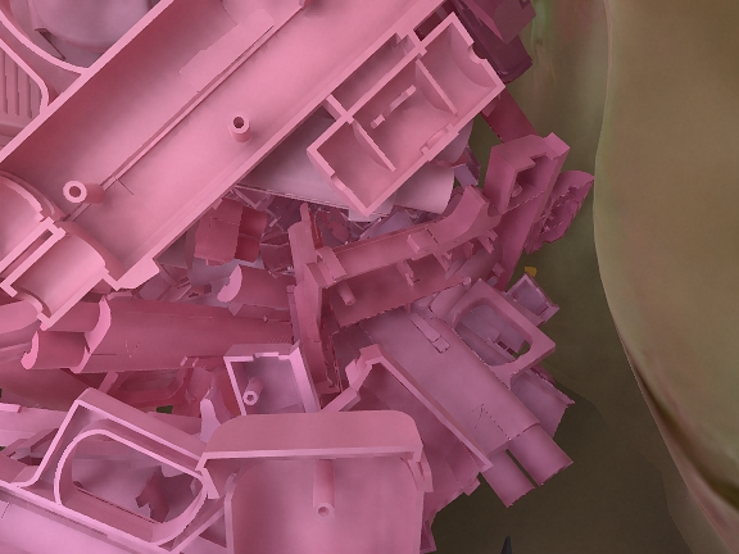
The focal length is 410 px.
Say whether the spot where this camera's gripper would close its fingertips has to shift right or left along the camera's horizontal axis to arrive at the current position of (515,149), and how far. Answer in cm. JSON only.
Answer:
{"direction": "right", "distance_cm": 6.2}

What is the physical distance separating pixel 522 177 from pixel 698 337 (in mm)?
120

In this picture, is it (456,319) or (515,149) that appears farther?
(456,319)

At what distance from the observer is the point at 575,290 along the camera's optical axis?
238 millimetres

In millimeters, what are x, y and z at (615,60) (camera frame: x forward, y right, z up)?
(77, 42, 38)

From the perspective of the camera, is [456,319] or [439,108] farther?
[456,319]

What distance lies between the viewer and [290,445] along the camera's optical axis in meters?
0.082

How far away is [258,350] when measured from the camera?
4.92 inches

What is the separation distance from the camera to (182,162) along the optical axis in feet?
0.308

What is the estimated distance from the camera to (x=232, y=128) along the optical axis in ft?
0.279

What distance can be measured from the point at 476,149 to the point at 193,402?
0.295 m

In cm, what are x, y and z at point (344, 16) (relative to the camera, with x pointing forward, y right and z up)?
(9.9, -0.7, 6.3)

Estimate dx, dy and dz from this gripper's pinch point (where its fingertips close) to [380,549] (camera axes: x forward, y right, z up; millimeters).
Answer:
(18, 14, -5)

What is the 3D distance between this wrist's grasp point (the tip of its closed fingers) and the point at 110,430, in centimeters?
5.8

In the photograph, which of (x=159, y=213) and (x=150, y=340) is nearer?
(x=159, y=213)

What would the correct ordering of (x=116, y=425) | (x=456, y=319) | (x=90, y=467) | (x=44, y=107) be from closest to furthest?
(x=44, y=107)
(x=116, y=425)
(x=90, y=467)
(x=456, y=319)

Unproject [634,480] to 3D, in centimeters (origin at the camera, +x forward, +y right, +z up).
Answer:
(16.6, 9.8, -7.6)

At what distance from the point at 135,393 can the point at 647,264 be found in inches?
8.25

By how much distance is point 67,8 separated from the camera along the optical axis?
0.283 ft

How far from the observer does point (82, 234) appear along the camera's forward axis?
0.087 meters

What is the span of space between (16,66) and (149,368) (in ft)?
0.405

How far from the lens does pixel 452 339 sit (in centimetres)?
19.3

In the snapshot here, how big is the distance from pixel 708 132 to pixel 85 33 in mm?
120

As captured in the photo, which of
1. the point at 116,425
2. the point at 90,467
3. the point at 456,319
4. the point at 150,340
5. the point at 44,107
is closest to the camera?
the point at 44,107

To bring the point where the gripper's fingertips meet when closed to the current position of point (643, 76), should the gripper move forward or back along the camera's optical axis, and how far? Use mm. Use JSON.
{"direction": "back", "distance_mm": 19}

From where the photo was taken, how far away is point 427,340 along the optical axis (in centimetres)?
19.3

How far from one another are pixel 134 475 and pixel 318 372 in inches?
2.88
